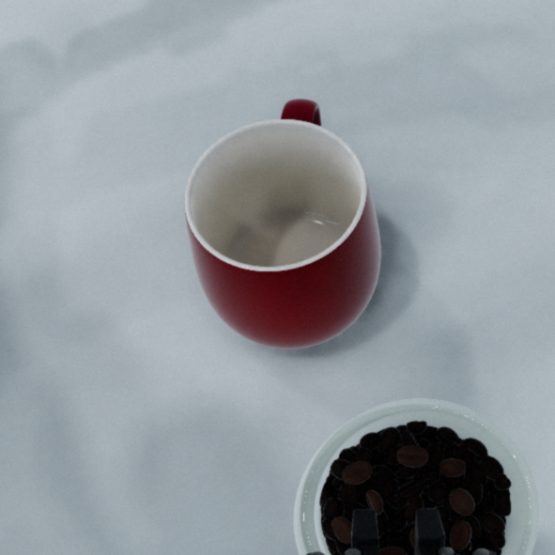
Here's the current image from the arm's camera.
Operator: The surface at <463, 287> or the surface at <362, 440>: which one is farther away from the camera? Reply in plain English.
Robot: It's the surface at <463, 287>.
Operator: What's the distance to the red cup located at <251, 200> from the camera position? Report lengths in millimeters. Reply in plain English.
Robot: The camera is 325 mm from the red cup located at <251, 200>.
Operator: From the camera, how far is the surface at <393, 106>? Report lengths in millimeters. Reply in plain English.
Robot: Around 374 mm.
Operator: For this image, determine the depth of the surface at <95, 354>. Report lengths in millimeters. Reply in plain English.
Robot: I'd say 320 mm.
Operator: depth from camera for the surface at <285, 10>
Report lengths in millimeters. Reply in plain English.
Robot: Its depth is about 430 mm.
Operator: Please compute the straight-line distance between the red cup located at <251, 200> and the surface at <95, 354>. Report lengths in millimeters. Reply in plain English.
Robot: Straight line: 121 mm.
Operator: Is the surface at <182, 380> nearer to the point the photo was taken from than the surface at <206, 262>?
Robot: No.
